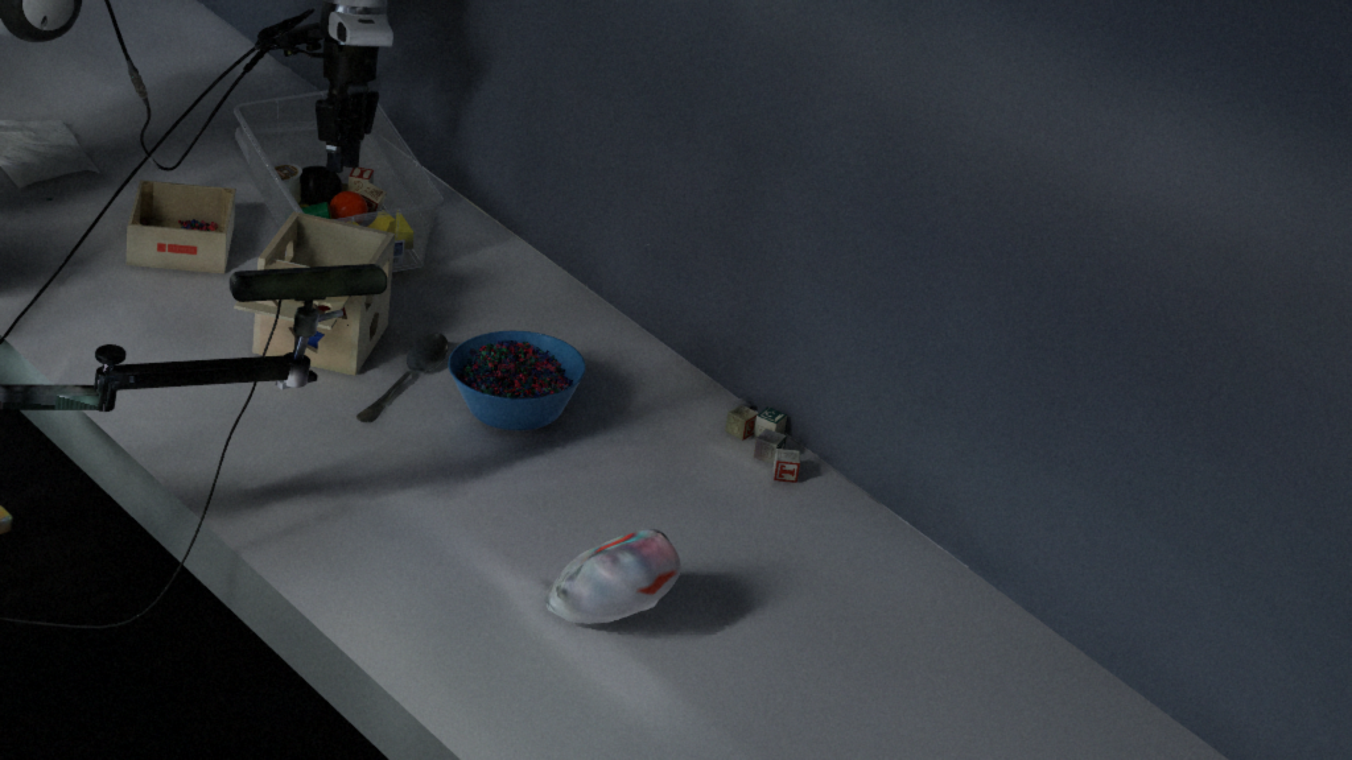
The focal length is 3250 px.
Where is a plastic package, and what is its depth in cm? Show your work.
Pixel: (596, 594)
Endpoints: (545, 603), (678, 557)
Apparent size = √((678 - 545)² + (603 - 557)²) = 141 px
Real size ≈ 17.0 cm
Distance = focal length · real size / apparent size = 3250 · 17.0 / 141 = 391.8 cm
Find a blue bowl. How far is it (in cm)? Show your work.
Pixel: (532, 416)
Endpoints: (454, 381), (580, 381)
Apparent size = 580 - 454 = 126 px
Real size ≈ 16.8 cm
Distance = focal length · real size / apparent size = 3250 · 16.8 / 126 = 433.3 cm
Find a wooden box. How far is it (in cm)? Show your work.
Pixel: (163, 214)
Endpoints: (128, 222), (232, 231)
Apparent size = √((232 - 128)² + (231 - 222)²) = 104 px
Real size ≈ 14.2 cm
Distance = focal length · real size / apparent size = 3250 · 14.2 / 104 = 443.8 cm
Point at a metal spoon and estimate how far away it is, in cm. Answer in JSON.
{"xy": [427, 360], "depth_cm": 424.5}
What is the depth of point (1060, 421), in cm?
379.2
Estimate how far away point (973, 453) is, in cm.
392.7
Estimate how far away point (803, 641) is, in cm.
381.3
